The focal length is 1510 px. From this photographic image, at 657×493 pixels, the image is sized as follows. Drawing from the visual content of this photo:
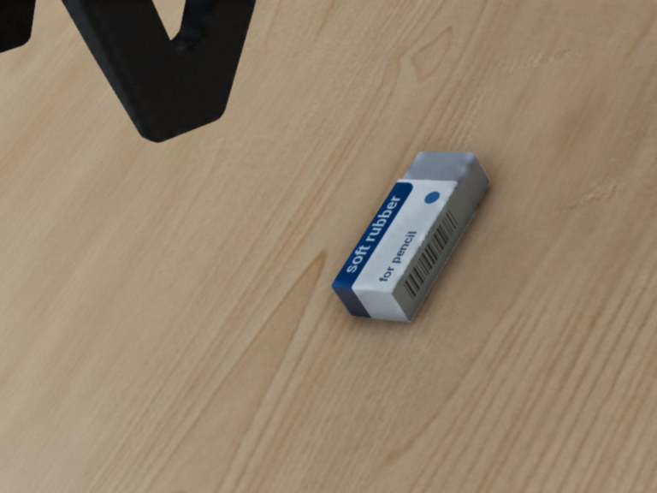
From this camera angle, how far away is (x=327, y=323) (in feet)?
1.15

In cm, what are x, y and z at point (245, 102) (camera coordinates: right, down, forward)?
(-2.4, -4.2, 44.1)

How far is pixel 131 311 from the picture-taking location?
1.291 feet

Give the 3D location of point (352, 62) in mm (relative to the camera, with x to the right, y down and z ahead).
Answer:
(7, -52, 428)

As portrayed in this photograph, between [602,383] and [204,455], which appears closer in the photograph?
[602,383]

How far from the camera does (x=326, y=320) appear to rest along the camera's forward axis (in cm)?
35.3

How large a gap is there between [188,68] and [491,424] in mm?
109

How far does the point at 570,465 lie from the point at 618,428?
12 mm

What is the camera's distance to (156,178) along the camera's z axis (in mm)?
435

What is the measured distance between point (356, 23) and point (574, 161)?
11.3 cm

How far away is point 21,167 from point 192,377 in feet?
0.47

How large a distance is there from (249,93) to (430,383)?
0.15 m

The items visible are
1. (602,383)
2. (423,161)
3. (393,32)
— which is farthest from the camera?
(393,32)

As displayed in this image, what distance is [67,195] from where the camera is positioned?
452mm

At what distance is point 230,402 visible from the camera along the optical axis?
0.35 metres

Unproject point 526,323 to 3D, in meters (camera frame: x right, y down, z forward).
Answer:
(0.042, 0.016, 0.320)

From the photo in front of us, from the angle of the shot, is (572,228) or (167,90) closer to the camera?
(167,90)

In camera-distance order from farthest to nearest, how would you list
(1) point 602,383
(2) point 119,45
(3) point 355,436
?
(3) point 355,436
(1) point 602,383
(2) point 119,45

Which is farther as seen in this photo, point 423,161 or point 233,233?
point 233,233

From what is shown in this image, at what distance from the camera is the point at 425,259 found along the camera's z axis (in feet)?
1.12

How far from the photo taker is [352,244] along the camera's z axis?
369 millimetres

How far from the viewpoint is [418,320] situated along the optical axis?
1.107 ft

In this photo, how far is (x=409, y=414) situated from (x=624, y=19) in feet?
0.41
